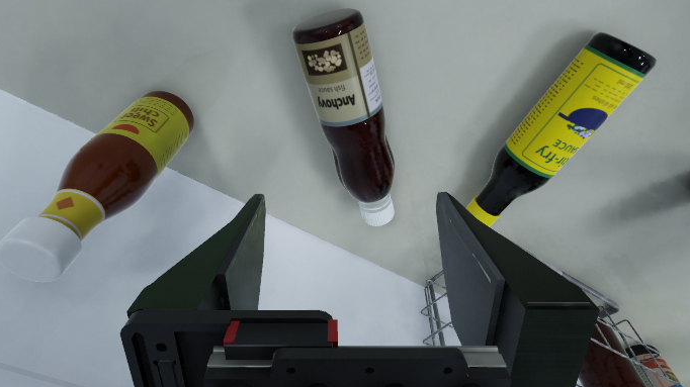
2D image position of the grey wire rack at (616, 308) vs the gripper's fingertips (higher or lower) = lower
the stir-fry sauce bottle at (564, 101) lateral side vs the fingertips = right
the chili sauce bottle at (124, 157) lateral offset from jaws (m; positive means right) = -0.147
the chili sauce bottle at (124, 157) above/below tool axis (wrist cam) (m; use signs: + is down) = -0.010
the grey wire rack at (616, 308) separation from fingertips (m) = 0.440
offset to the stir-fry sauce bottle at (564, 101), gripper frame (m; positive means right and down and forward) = [0.161, -0.037, 0.102]
